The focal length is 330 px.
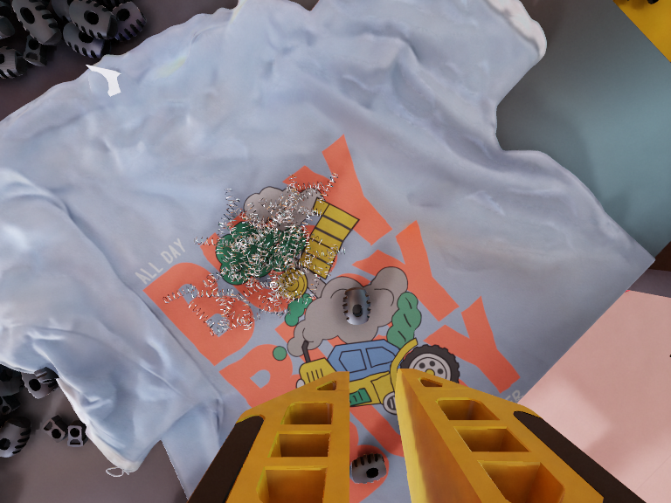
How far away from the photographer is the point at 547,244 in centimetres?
19.9

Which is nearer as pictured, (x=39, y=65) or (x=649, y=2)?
(x=39, y=65)

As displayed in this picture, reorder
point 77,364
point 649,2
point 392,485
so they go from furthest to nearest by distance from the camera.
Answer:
point 649,2
point 392,485
point 77,364

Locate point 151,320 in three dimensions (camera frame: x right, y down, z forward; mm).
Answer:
(-110, 41, 198)

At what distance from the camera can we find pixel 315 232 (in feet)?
0.649

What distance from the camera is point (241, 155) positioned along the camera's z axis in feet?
0.638

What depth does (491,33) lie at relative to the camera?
0.187m

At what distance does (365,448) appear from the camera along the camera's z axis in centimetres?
20.6

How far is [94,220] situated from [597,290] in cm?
30.4

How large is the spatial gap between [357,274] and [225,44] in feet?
0.480

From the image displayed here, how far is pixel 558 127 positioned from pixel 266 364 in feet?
0.752

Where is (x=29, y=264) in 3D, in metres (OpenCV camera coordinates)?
(-0.174, 0.007, 0.187)

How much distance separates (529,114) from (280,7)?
154 millimetres

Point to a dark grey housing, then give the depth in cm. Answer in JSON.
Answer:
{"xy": [18, 430], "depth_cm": 19.2}

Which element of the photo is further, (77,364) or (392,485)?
(392,485)

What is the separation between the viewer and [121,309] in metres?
0.192

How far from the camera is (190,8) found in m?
0.190

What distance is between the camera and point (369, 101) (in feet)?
0.589
